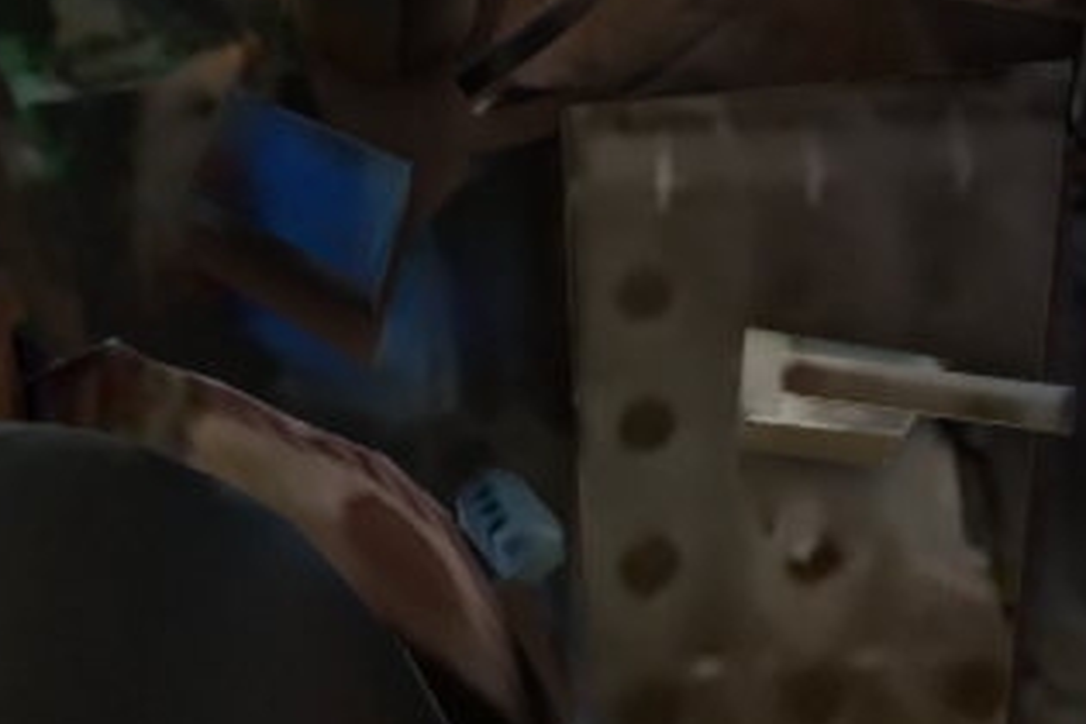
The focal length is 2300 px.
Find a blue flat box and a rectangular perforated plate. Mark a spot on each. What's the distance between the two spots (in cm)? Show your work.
Blue flat box: at (263, 198), depth ≈ 57.0 cm
Rectangular perforated plate: at (780, 318), depth ≈ 56.5 cm
Gap in the image plane ≈ 13.1 cm
Depth gap = 57.0 − 56.5 = 0.5 cm
Distance = √(gap in the image plane² + depth gap²) = √(13.1² + 0.5²) = 13.1 cm
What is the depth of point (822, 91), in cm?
59.1
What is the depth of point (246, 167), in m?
0.575
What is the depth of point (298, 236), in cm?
56.6
